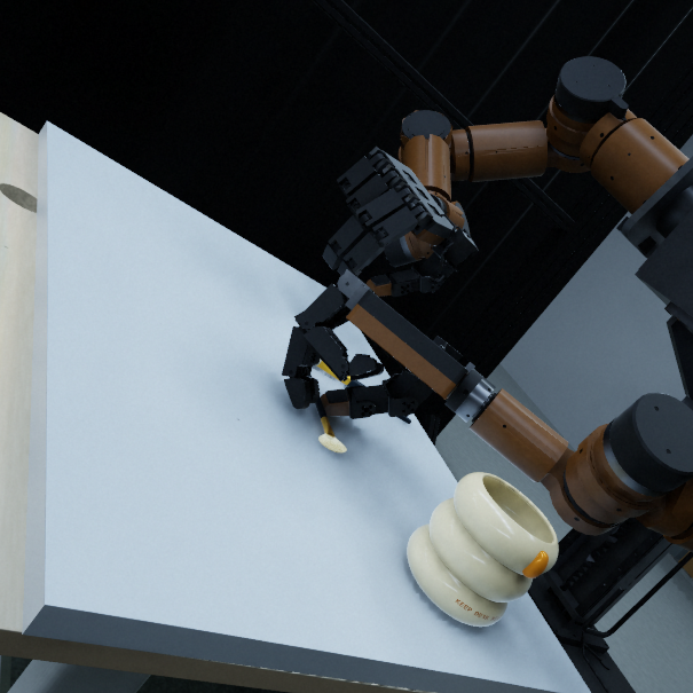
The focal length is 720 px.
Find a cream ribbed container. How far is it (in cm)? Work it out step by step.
Position in the image: (474, 540)
Opposite edges: (437, 506), (524, 593)
Size in the image = √((524 - 437)² + (593 - 506)²) = 123 px
Real size ≈ 10.2 cm
Depth = focal length · real size / size in the image = 720 · 10.2 / 123 = 59.7 cm
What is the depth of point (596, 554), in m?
1.334
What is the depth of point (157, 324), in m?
0.672
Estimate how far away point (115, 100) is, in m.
1.612
